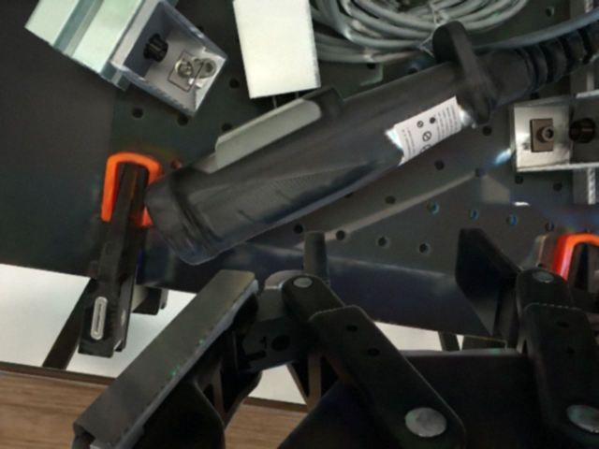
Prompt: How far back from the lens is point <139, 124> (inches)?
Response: 10.0

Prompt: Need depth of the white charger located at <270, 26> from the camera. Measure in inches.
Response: 9.0

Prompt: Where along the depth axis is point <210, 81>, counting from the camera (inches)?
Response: 9.9

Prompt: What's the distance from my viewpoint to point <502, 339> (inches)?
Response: 11.5

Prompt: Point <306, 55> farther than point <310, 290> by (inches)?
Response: 4.5

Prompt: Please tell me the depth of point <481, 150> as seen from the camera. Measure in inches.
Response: 10.7

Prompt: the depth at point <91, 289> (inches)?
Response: 8.9

